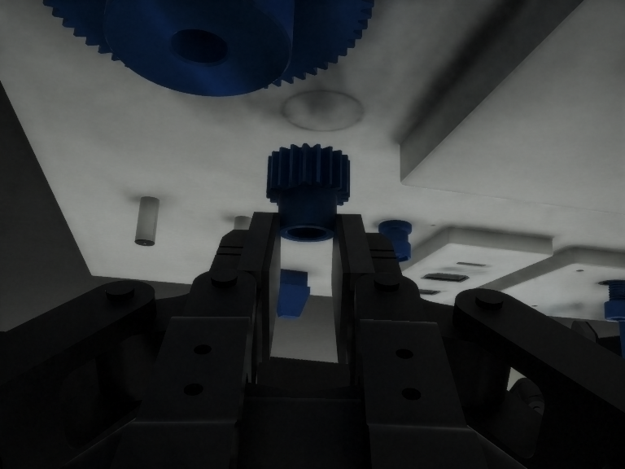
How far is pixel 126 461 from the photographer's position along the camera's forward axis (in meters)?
0.062

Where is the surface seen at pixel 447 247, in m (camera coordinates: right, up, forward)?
(0.058, -0.006, 0.259)

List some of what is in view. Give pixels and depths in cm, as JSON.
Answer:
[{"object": "small blue gear", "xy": [299, 195], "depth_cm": 15.2}]

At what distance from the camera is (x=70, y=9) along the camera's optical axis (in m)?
0.115

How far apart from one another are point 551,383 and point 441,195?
13.7 centimetres

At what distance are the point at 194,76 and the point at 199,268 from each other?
0.789 ft

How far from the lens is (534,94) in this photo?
0.426ft

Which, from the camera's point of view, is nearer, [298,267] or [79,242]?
[79,242]

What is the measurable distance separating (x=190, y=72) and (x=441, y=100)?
70mm

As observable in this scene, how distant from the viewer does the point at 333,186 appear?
0.502ft

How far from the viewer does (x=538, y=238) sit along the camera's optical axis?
0.264m

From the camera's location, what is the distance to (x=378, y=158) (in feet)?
0.642

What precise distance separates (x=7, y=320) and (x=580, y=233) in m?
0.567

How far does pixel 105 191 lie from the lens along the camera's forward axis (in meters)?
0.235

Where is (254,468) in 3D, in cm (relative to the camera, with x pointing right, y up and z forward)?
(-0.7, -2.8, 7.3)

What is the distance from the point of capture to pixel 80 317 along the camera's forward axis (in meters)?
0.102

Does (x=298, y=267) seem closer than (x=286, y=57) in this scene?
No

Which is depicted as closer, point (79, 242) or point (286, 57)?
point (286, 57)
